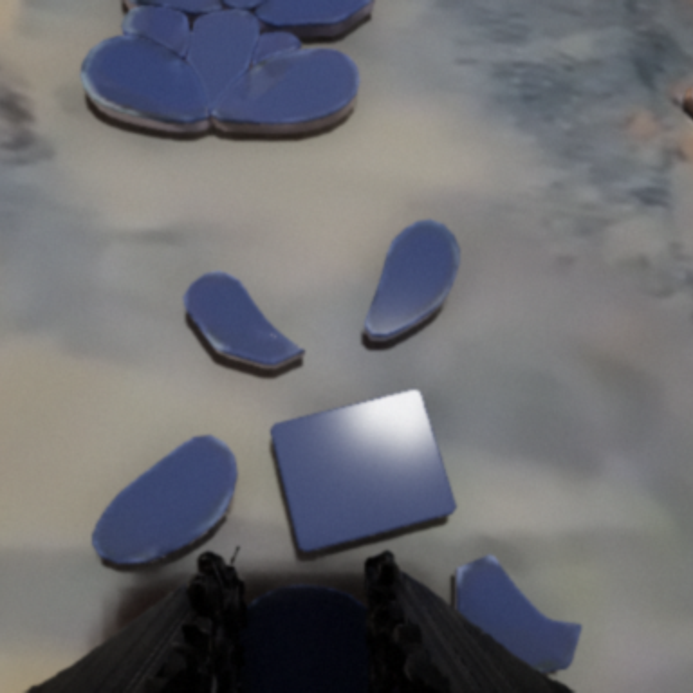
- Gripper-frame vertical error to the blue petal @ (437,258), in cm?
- Up 3.5 cm
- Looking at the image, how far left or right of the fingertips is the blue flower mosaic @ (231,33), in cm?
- Left 1.2 cm
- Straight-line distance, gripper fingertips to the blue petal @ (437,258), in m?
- Around 0.055 m
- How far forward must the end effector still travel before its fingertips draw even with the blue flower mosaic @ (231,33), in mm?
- Around 61 mm
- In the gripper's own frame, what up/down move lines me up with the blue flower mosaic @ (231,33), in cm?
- Up 6.8 cm
